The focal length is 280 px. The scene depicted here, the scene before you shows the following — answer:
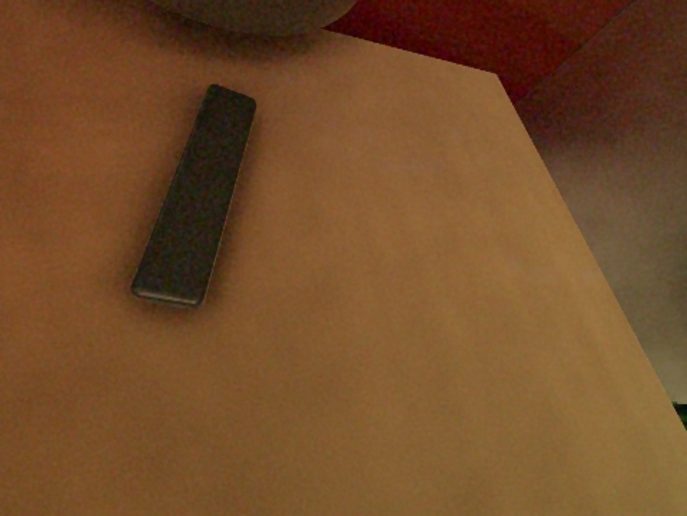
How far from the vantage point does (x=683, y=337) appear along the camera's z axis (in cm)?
57.5

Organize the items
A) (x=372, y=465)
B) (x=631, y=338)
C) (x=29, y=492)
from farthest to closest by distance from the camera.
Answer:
(x=631, y=338)
(x=372, y=465)
(x=29, y=492)

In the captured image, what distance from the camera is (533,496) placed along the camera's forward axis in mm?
115

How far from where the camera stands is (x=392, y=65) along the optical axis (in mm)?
185

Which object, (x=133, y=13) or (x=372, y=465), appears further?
(x=133, y=13)

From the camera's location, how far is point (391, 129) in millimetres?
160

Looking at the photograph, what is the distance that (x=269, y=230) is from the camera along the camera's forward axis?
10.6 centimetres

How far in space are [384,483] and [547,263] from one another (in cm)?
15.0

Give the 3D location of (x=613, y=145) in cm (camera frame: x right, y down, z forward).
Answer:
(56.6, -24.0, 66.4)

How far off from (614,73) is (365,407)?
91.2 cm

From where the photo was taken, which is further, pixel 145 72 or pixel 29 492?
pixel 145 72

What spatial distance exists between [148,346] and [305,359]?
0.159 feet

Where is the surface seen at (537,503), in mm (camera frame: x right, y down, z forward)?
(72, 94, 115)

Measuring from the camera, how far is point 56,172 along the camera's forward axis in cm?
8.1

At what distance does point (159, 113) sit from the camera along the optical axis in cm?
10.3

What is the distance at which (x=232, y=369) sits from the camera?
8.4cm

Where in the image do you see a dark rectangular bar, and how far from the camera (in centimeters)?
(211, 178), 9.3 centimeters

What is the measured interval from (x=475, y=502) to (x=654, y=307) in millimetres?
741
